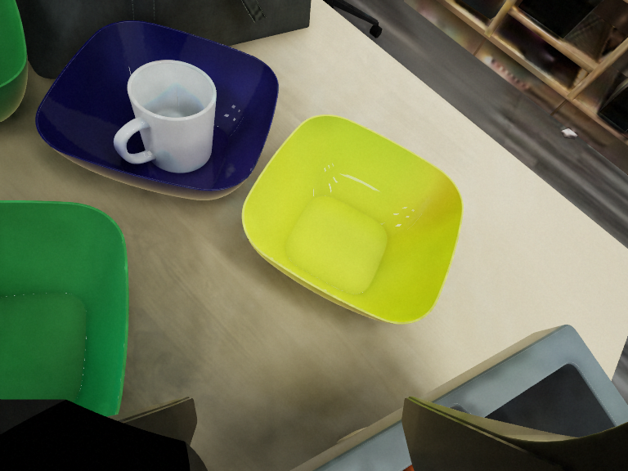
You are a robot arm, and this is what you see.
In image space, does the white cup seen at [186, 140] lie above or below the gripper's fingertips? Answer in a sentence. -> The white cup seen at [186, 140] appears above the gripper's fingertips in the image.
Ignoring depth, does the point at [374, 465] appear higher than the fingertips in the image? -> No.
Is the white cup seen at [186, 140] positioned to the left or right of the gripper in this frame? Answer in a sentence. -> Aligning the TCP with the white cup requires a shift to the left.
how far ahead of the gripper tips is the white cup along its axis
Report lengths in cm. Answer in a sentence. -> Moving straight along its axis, the tool tip reaches the level of the white cup after 28.3 centimeters.
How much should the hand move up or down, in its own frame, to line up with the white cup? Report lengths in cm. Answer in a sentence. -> In the tool frame, the up-or-down offset from the tool line to the white cup is 3.5 centimeters up.
